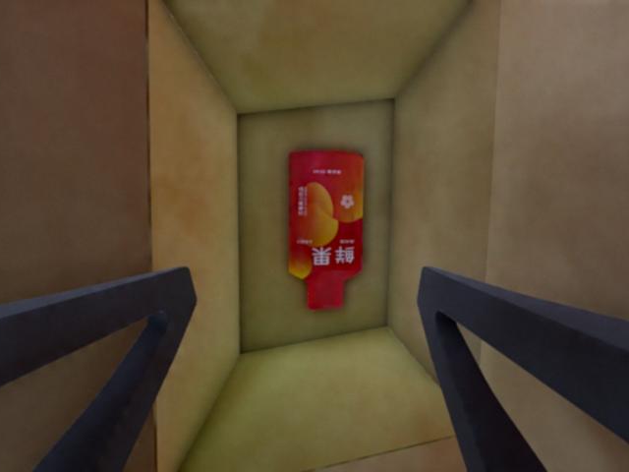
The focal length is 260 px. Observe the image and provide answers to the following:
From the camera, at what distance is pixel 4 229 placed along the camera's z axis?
8.0 cm

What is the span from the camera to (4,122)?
79 mm

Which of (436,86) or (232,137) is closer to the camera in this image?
(436,86)

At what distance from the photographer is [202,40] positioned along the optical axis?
0.460 ft

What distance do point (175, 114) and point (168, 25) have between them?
37 millimetres

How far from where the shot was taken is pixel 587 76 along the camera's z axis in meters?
0.067

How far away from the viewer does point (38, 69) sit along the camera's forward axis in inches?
3.30

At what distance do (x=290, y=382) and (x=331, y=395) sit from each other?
0.037 meters

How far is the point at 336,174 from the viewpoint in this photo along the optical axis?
0.733ft

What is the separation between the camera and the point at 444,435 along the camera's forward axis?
0.405 ft

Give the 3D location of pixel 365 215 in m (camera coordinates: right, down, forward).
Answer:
(0.049, -0.019, 0.242)

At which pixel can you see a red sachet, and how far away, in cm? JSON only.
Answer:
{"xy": [314, 231], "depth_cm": 22.9}

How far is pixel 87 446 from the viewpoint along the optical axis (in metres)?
0.056

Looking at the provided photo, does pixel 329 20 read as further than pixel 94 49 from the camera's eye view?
Yes

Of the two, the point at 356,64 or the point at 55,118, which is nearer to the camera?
the point at 55,118

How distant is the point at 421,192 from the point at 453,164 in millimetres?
40

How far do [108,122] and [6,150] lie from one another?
0.093 feet

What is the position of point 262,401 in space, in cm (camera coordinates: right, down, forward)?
(-3.3, 11.0, 17.5)
